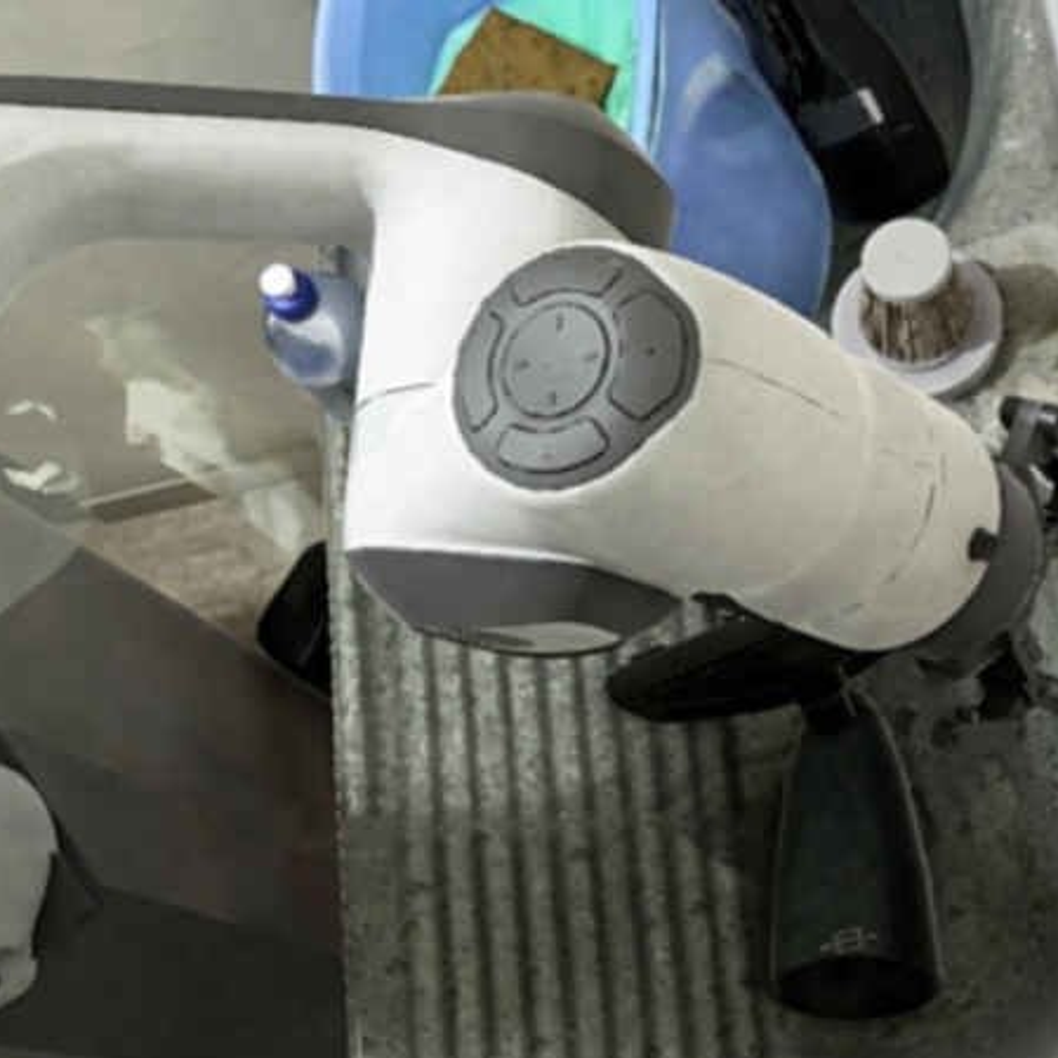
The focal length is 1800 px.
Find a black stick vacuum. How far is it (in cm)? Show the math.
Position in the image: (790, 43)
Edge pixels: (792, 122), (904, 64)
Span in the image = sqrt((904 - 792)^2 + (122 - 64)^2) = 126 px
Physical span: about 8.2 cm
Depth = focal length * physical span / span in the image = 1800 * 8.2 / 126 = 117.1 cm
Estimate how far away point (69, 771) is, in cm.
121.5
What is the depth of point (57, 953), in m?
1.14
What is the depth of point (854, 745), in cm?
115.8
